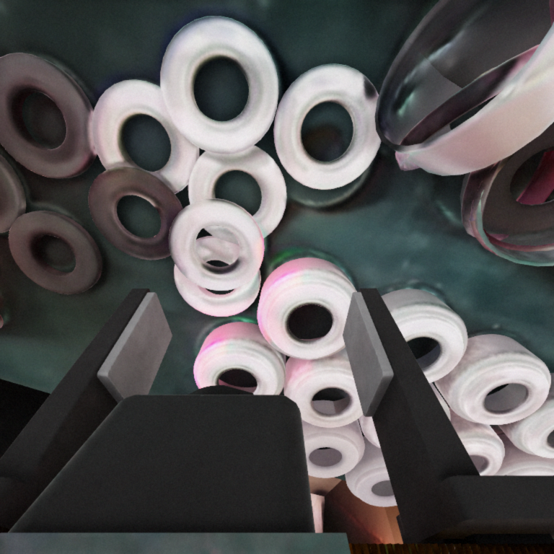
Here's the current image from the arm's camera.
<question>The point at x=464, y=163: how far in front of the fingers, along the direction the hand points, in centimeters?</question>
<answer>3.2 centimeters</answer>
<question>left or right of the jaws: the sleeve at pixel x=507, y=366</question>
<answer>right</answer>
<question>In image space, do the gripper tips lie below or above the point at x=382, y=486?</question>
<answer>above</answer>
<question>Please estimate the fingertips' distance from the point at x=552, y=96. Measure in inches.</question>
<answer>4.9 inches</answer>
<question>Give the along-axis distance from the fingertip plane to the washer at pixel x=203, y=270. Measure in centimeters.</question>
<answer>5.5 centimeters</answer>
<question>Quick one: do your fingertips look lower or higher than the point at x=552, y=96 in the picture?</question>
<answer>lower</answer>
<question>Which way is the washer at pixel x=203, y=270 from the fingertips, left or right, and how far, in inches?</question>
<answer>1.5 inches to the left</answer>
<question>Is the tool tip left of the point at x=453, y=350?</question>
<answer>yes</answer>
